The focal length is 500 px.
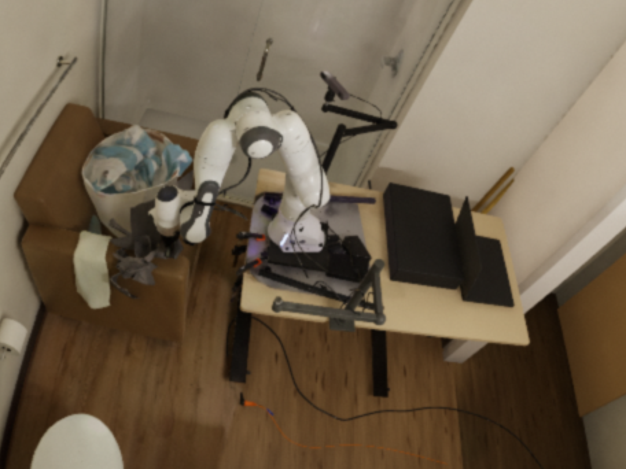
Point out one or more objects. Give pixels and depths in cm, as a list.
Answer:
- pale green towel (84,265): 181.6 cm
- laptop (490,279): 205.7 cm

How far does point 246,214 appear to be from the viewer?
9.928 ft

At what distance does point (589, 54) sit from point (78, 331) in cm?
274.9

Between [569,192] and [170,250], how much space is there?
1682 millimetres

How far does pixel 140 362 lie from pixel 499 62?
2176 millimetres

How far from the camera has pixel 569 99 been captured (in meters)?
2.059

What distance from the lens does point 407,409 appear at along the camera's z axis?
2526 millimetres

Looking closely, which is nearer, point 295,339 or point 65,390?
point 65,390

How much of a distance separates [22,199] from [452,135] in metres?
1.932

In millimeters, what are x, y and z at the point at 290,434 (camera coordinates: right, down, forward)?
(-130, 969, 2288)

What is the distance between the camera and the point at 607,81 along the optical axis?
6.007 feet

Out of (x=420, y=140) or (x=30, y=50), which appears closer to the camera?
(x=30, y=50)

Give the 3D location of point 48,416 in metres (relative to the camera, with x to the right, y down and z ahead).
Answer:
(-1.267, 0.814, 2.002)

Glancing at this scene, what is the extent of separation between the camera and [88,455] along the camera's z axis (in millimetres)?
1593

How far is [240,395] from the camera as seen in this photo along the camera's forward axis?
7.659ft

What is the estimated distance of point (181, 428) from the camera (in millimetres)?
2163

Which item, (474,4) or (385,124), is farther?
(385,124)

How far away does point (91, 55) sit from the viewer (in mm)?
2166
